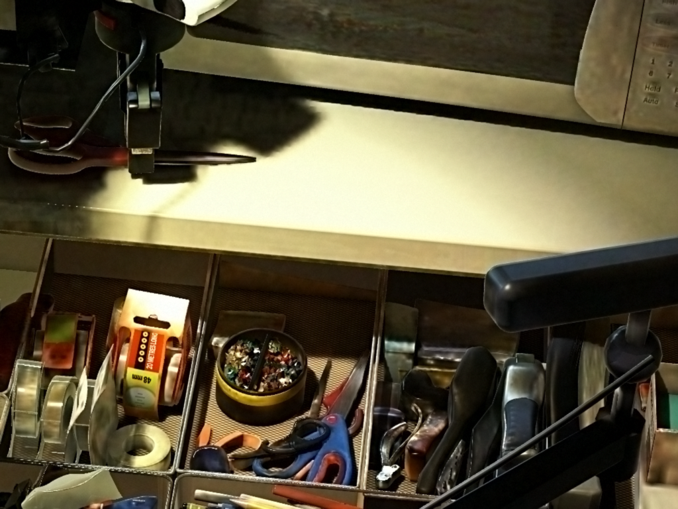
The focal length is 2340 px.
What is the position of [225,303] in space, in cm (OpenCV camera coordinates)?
(-10.5, 4.6, 216.8)

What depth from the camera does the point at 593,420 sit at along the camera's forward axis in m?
1.98

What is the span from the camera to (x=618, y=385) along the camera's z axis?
1.20 metres

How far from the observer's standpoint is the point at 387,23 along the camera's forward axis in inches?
78.54

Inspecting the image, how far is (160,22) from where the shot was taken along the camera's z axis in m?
1.87

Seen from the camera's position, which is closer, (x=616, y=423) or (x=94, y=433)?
(x=616, y=423)

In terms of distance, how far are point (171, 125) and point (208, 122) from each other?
0.108 ft

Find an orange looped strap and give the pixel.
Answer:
[226,441]

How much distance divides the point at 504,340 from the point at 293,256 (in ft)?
0.79

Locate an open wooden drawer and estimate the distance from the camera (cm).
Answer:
(226, 279), 218.1 cm

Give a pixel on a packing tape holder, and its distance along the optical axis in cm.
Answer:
(151, 374), 200.7 cm

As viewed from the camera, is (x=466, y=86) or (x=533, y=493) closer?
(x=533, y=493)

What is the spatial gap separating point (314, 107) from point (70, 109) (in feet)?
0.71

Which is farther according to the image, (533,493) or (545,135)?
(545,135)

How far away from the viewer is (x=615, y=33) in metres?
1.96

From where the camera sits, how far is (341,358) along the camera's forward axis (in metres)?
2.12

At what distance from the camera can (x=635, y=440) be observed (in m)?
1.29

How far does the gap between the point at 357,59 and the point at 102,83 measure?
0.23m

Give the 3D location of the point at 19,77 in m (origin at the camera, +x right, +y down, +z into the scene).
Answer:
(-0.285, -0.157, 2.084)

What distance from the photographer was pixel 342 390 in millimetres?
2067
